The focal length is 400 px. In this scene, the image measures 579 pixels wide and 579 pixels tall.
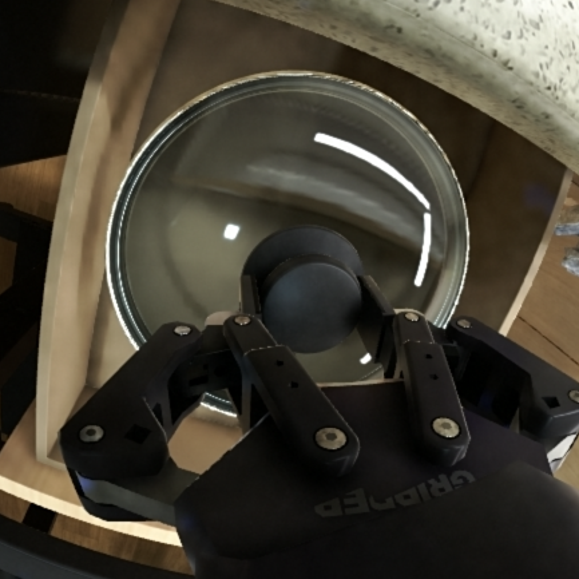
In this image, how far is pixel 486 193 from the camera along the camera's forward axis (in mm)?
248

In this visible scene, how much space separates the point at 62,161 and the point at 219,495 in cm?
101.8

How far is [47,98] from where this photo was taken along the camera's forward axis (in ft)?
0.546

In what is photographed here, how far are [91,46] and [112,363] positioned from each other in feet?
0.758

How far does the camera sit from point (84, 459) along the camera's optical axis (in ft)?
0.220

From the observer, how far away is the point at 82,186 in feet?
0.518

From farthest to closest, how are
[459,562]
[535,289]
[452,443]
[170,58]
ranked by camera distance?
1. [535,289]
2. [170,58]
3. [452,443]
4. [459,562]

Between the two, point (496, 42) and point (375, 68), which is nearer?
point (496, 42)

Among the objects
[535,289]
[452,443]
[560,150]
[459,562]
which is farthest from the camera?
[535,289]

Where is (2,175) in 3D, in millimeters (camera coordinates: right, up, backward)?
(-764, 292, -824)

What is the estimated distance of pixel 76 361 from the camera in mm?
243

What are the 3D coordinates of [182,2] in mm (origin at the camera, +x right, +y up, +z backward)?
(-63, 179, -193)

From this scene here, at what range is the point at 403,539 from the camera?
0.038 m

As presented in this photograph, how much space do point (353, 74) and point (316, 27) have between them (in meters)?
0.136

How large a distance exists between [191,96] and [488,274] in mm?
218

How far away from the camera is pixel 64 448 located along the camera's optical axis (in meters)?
0.067

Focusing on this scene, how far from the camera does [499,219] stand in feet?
0.755

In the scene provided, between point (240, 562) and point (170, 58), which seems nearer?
point (240, 562)

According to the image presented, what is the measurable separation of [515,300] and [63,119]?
287mm

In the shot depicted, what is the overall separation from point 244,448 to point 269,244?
0.332 ft

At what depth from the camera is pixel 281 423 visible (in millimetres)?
80

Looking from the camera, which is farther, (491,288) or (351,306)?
(491,288)

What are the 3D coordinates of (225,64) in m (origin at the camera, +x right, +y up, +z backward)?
(-0.037, 0.138, -0.214)
